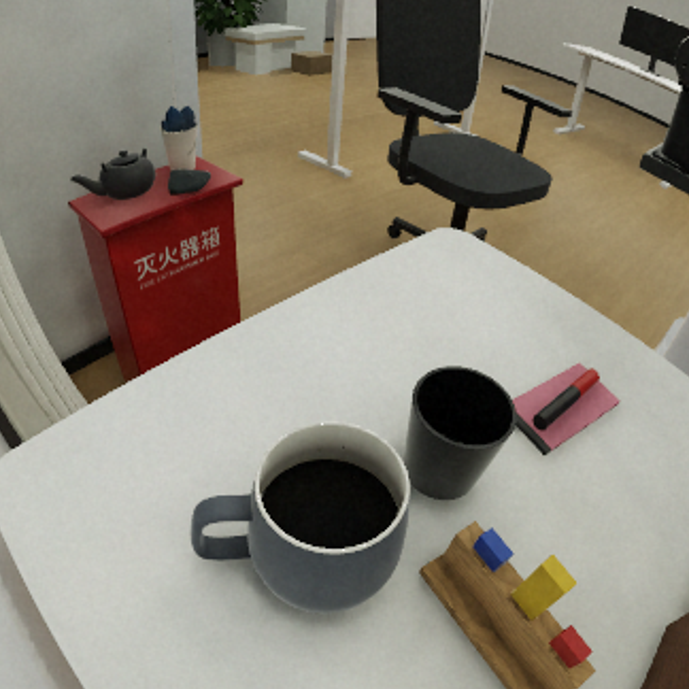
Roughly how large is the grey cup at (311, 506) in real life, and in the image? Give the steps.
Actual span ≈ 10.3 cm
Edge pixels: (267, 588), (355, 425)
Span in the image = √((355 − 267)² + (588 − 425)²) = 185 px
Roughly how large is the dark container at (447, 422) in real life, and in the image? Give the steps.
Actual span ≈ 9.1 cm
Edge pixels: (450, 499), (470, 368)
Span in the image = √((470 − 450)² + (499 − 368)²) = 133 px
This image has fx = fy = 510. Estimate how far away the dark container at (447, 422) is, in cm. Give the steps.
Distance = focal length × actual span / span in the image = 510 × 9.1 / 133 = 34.9 cm
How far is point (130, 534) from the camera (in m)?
0.323
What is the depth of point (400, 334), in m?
0.464
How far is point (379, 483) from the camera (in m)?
0.304
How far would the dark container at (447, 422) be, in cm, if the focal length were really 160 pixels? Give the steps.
Distance = focal length × actual span / span in the image = 160 × 9.1 / 133 = 10.9 cm
